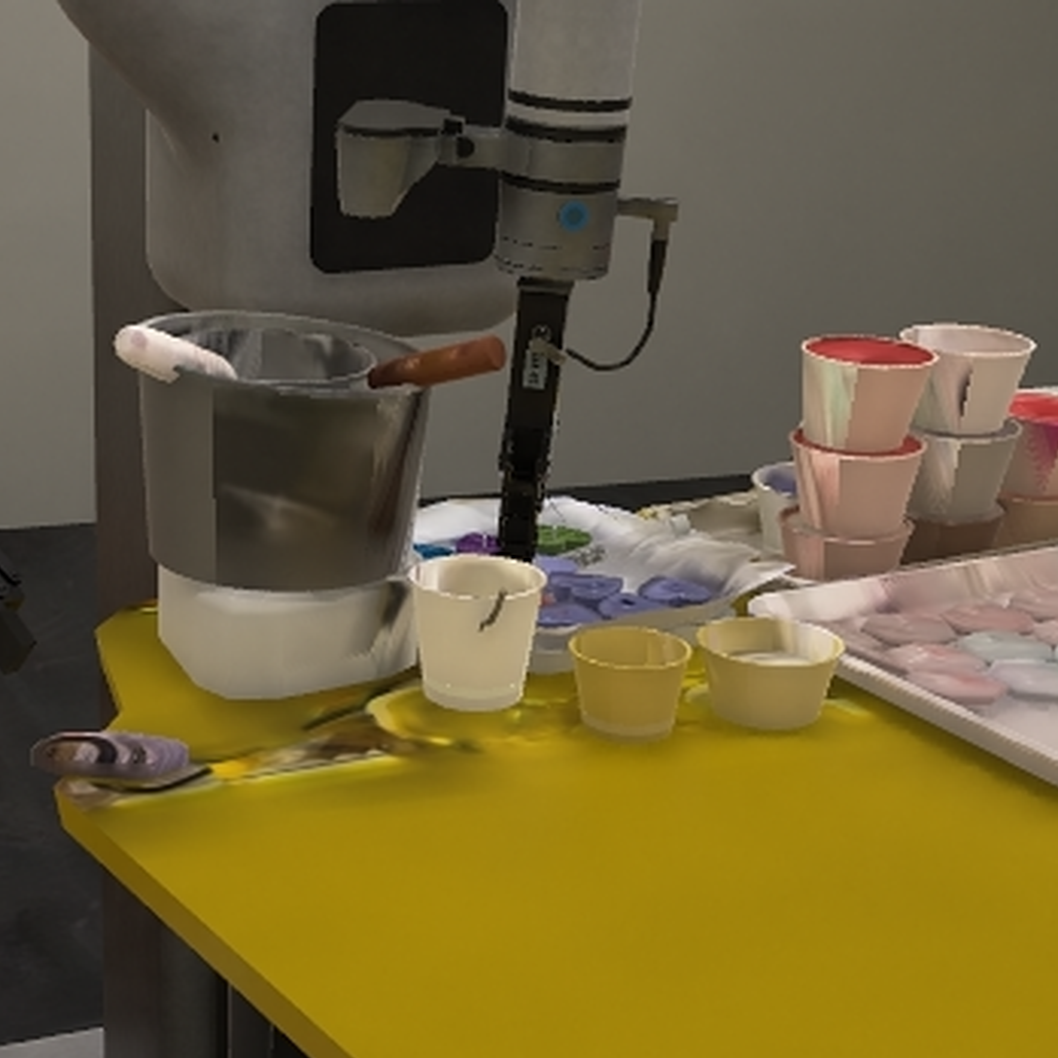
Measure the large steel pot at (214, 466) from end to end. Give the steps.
Actual size: about 13.3 cm
Edge pixels: (146, 472), (419, 494)
Size in the image = sqrt((419 - 146)^2 + (494 - 472)^2) = 274 px
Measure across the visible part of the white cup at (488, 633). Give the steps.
Actual size: about 5.5 cm
Edge pixels: (417, 633), (534, 633)
Size in the image = 534 - 417 = 117 px
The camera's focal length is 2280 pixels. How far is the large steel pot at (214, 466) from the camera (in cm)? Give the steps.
Depth = focal length * actual size / size in the image = 2280 * 13.3 / 274 = 110.7 cm
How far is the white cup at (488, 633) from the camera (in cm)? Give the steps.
Depth = focal length * actual size / size in the image = 2280 * 5.5 / 117 = 107.2 cm
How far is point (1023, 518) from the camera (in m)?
1.280
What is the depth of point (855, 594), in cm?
120.1
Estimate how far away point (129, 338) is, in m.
1.041
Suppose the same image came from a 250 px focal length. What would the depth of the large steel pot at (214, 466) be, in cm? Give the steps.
Depth = focal length * actual size / size in the image = 250 * 13.3 / 274 = 12.1 cm
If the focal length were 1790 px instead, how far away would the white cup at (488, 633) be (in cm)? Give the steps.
Depth = focal length * actual size / size in the image = 1790 * 5.5 / 117 = 84.1 cm
